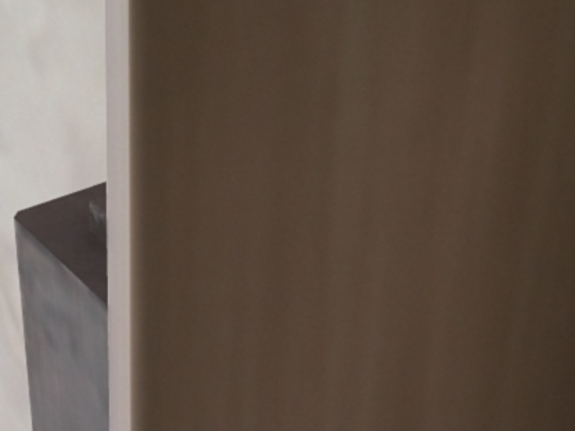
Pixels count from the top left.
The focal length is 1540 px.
<question>Depth of the surface at (539, 104) from the viewer?
a: 18.6 cm
b: 8.8 cm</question>
<answer>a</answer>
<question>Depth of the surface at (369, 66) from the viewer?
a: 6.6 cm
b: 17.8 cm
c: 10.8 cm</question>
<answer>b</answer>
<question>Depth of the surface at (416, 55) from the viewer?
a: 6.7 cm
b: 10.9 cm
c: 17.9 cm
d: 4.1 cm</question>
<answer>c</answer>
<question>Depth of the surface at (398, 340) from the viewer?
a: 4.3 cm
b: 19.9 cm
c: 2.0 cm
d: 9.2 cm</question>
<answer>b</answer>
<question>Depth of the surface at (308, 33) from the viewer?
a: 17.4 cm
b: 27.9 cm</question>
<answer>a</answer>
<question>Depth of the surface at (390, 61) from the viewer?
a: 10.1 cm
b: 17.8 cm</question>
<answer>b</answer>
